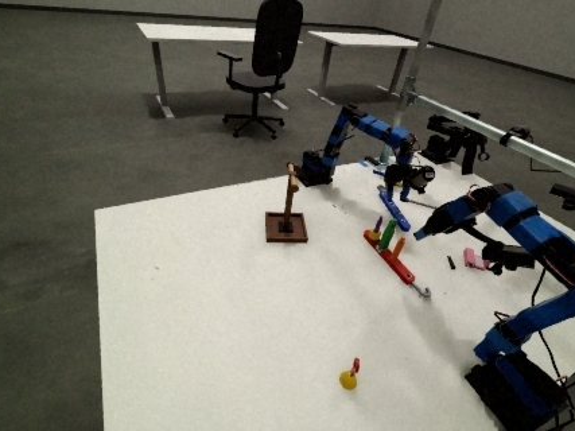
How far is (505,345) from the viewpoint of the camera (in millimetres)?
446

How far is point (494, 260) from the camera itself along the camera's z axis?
0.463m

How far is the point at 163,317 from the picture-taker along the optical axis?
0.530 metres

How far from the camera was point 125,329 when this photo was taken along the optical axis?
0.506 meters

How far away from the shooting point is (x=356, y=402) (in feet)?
1.492

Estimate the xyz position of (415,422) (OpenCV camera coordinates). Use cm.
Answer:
(19.1, 30.9, 44.2)

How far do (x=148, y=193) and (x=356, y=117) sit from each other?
1.698 meters

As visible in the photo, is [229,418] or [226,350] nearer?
[229,418]

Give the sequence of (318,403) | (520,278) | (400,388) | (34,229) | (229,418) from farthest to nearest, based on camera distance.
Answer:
(34,229) > (520,278) > (400,388) > (318,403) > (229,418)

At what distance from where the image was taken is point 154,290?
0.571m

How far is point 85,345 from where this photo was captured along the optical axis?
1193mm

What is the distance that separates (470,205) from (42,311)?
164.0 centimetres

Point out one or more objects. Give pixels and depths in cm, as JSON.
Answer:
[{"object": "red bar", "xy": [385, 255], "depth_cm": 69.4}, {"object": "perch", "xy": [284, 221], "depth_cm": 72.4}, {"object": "green bar", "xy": [391, 228], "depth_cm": 66.8}, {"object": "blue bar", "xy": [391, 206], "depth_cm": 85.2}, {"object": "bell", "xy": [346, 383], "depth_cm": 46.5}]

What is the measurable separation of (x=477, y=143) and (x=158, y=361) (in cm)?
111.0

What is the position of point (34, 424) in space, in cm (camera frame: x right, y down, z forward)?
(-84.0, 69.5, 97.8)

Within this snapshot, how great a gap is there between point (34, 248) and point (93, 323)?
2.099ft

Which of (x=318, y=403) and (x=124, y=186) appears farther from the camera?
(x=124, y=186)

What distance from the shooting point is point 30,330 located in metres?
1.215
